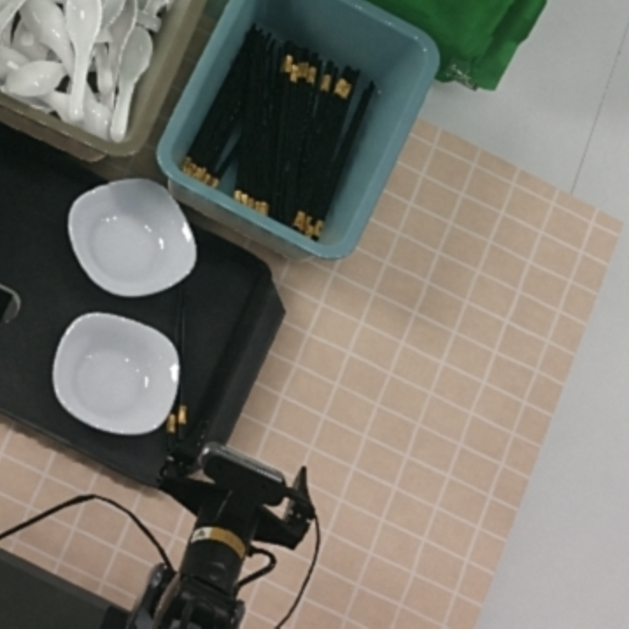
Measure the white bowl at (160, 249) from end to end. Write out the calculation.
True size ≈ 12.6 cm
Endpoints: (110, 184), (154, 294)
Size in the image = √((154 - 110)² + (294 - 184)²) = 118 px
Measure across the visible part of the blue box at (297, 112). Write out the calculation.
True size ≈ 22.7 cm
Endpoints: (198, 63), (395, 162)
Size in the image = √((395 - 198)² + (162 - 63)²) = 220 px
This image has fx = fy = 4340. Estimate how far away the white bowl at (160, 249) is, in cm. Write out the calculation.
Distance = focal length · true size / size in the image = 4340 · 12.6 / 118 = 463.4 cm
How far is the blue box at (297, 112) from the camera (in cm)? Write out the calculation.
Distance = focal length · true size / size in the image = 4340 · 22.7 / 220 = 447.8 cm
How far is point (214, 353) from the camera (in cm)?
441.1
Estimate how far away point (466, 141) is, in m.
4.624
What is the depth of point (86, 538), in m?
4.278
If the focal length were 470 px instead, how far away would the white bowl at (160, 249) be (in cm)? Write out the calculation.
Distance = focal length · true size / size in the image = 470 · 12.6 / 118 = 50.2 cm
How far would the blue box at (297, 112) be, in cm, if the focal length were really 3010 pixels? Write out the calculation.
Distance = focal length · true size / size in the image = 3010 · 22.7 / 220 = 310.6 cm
